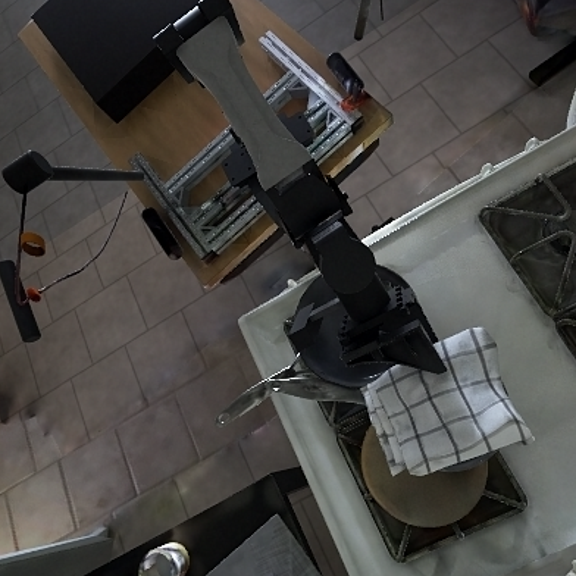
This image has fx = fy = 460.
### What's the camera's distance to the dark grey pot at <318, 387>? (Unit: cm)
Roughly 64.4 cm.

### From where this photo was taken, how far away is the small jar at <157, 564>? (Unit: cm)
Roughly 95.4 cm.

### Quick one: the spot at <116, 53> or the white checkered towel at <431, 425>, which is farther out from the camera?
The spot at <116, 53>.

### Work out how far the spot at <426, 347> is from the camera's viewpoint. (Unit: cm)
Roughly 53.8 cm.

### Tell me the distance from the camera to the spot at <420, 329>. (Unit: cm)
Roughly 51.3 cm.

